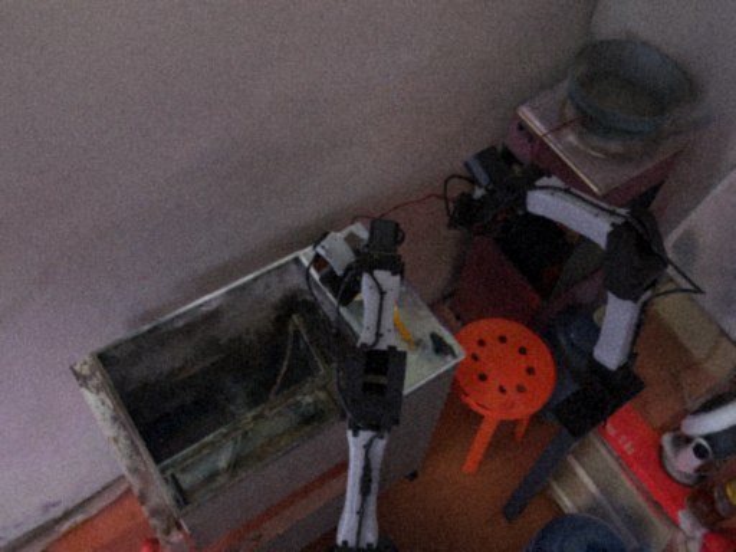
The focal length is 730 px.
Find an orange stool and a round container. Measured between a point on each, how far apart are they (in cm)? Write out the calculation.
Orange stool: pixel (500, 375), depth ≈ 192.2 cm
Round container: pixel (607, 91), depth ≈ 168.8 cm
Offset in the image plane ≈ 71.6 cm
Depth offset = 192.2 - 168.8 = 23.4 cm
Straight-line distance = sqrt(offset in the image plane^2 + depth offset^2) = sqrt(71.6^2 + 23.4^2) = 75.3 cm
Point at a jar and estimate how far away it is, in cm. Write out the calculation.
Pixel: (715, 508)
Opposite edges: (704, 483), (715, 527)
Span in pixels = sqrt((715 - 704)^2 + (527 - 483)^2) = 45 px
Actual span ≈ 10.3 cm
Depth = focal length * actual span / span in pixels = 730 * 10.3 / 45 = 167.1 cm
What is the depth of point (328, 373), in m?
1.695
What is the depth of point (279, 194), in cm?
157.4
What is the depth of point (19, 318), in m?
1.380
